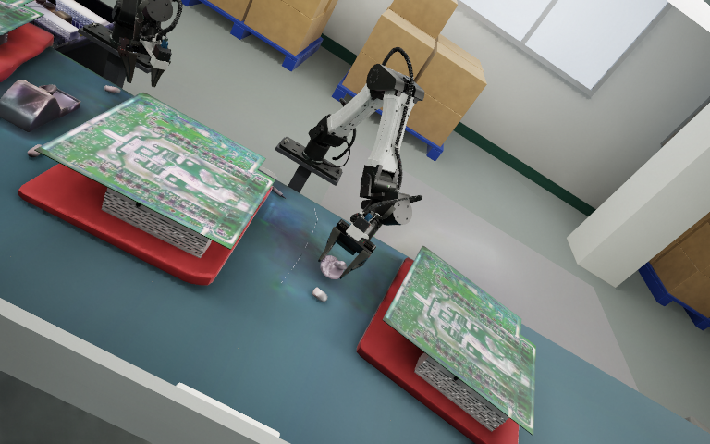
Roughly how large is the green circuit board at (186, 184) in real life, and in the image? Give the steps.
Physical size ≈ 35.9 cm
Endpoints: (78, 126), (249, 219)
Apparent size = √((249 - 78)² + (219 - 126)²) = 195 px
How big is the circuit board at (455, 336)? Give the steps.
Physical size ≈ 35.8 cm
Endpoints: (396, 292), (534, 395)
Apparent size = √((534 - 396)² + (395 - 292)²) = 172 px
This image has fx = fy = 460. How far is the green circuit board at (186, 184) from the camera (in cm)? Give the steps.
Depth = focal length × physical size / apparent size = 460 × 35.9 / 195 = 84.7 cm
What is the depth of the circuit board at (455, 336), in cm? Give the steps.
Depth = focal length × physical size / apparent size = 460 × 35.8 / 172 = 95.7 cm
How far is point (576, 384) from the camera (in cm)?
125.9
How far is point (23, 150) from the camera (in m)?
0.872
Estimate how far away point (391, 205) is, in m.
1.017
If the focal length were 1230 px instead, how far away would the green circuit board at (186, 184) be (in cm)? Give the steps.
Depth = focal length × physical size / apparent size = 1230 × 35.9 / 195 = 226.4 cm
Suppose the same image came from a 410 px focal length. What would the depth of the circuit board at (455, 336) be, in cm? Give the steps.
Depth = focal length × physical size / apparent size = 410 × 35.8 / 172 = 85.3 cm
